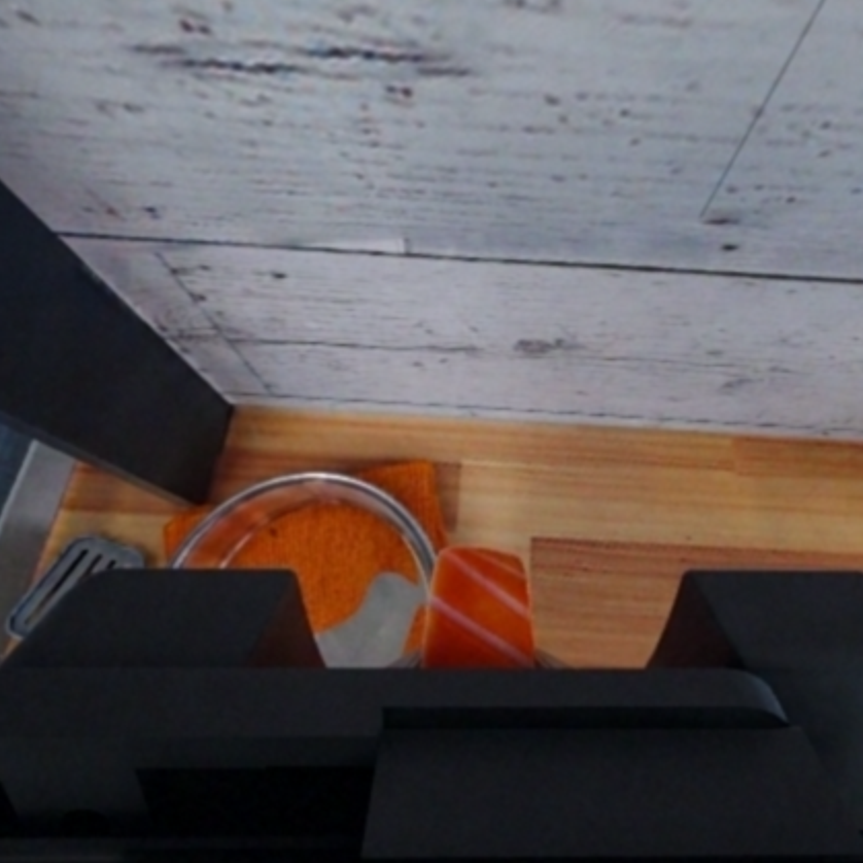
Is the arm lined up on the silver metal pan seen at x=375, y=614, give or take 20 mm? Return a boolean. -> false
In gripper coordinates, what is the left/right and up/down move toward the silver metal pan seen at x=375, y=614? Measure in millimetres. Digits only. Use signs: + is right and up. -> (-37, -34)
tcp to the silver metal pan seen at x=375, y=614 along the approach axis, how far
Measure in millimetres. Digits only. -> 50
